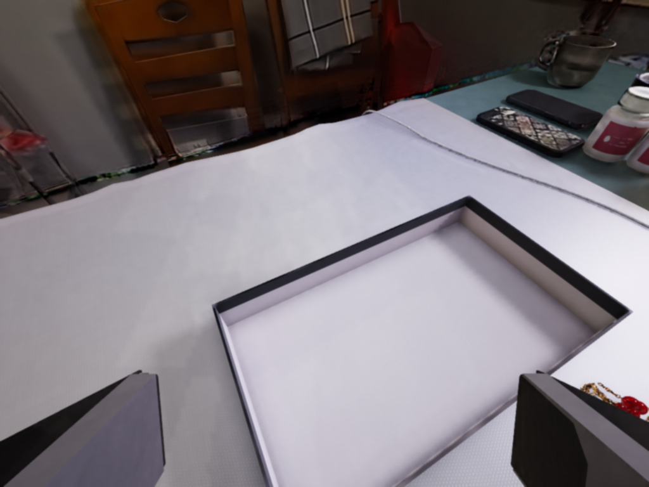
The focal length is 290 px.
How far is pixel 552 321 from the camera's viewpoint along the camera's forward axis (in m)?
0.277

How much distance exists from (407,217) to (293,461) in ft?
0.958

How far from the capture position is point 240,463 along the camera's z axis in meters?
0.213

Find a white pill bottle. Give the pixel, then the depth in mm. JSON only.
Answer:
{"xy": [618, 122], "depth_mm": 418}

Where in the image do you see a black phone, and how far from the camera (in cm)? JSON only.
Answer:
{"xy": [557, 113], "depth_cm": 54.6}

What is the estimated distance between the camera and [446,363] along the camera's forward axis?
25.4cm

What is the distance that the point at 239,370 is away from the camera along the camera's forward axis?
0.805 ft

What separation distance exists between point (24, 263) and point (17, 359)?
13.7 cm

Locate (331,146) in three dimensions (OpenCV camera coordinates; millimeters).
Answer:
(13, -171, 511)

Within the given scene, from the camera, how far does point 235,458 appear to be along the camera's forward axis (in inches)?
8.45

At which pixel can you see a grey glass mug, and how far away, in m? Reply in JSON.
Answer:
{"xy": [566, 68], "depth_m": 0.623}

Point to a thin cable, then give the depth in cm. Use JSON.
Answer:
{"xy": [381, 114], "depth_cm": 56.4}

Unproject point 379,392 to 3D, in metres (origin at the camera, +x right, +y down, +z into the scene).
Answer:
(0.045, 0.123, 0.239)

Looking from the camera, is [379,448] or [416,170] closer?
[379,448]

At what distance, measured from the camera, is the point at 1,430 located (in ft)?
0.758

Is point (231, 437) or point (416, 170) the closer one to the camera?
point (231, 437)

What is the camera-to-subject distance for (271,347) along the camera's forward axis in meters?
0.268

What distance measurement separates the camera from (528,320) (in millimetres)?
278

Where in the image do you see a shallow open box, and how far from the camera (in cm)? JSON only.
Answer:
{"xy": [388, 344], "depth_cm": 26.7}

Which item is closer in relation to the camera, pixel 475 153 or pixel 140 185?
pixel 140 185

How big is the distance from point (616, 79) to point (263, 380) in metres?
0.993

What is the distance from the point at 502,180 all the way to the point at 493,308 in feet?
0.775
